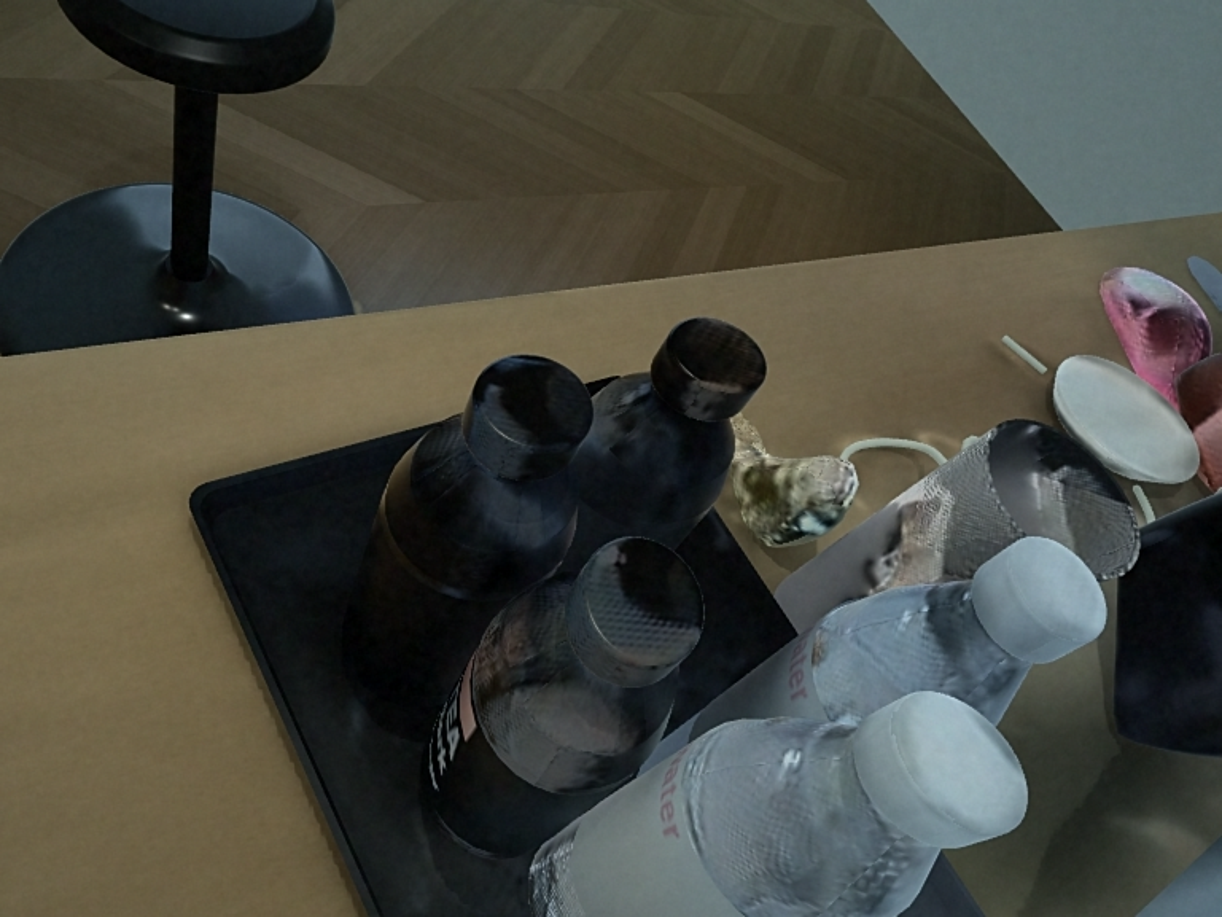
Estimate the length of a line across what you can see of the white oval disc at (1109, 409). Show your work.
True size ~ 12.4 cm
Edges: (1059, 366), (1189, 479)
Size in pixels = sqrt((1189 - 1059)**2 + (479 - 366)**2) = 172 px
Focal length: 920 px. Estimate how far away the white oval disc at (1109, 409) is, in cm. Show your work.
Depth = focal length * true size / size in pixels = 920 * 12.4 / 172 = 66.3 cm
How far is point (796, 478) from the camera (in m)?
0.482
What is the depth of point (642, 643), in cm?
24.3
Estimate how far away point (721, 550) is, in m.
0.493
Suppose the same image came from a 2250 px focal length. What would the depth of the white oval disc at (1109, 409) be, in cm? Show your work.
Depth = focal length * true size / size in pixels = 2250 * 12.4 / 172 = 162.2 cm
